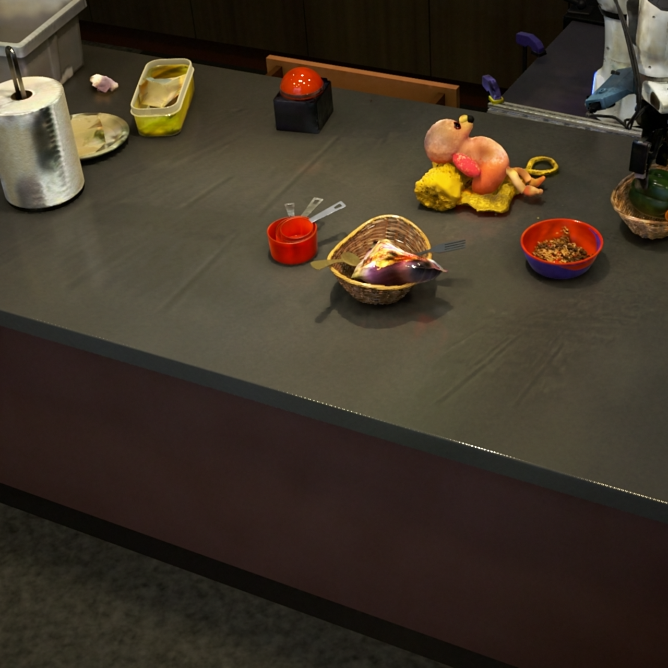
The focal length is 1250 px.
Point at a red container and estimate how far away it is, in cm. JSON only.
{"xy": [301, 251], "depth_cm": 221.6}
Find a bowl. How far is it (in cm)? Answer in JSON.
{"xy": [531, 240], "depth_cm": 219.4}
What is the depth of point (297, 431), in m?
2.50
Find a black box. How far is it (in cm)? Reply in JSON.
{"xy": [297, 95], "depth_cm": 257.2}
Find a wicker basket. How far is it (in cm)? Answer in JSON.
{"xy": [359, 239], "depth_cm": 219.5}
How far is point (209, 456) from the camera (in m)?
2.69
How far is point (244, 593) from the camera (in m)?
2.83
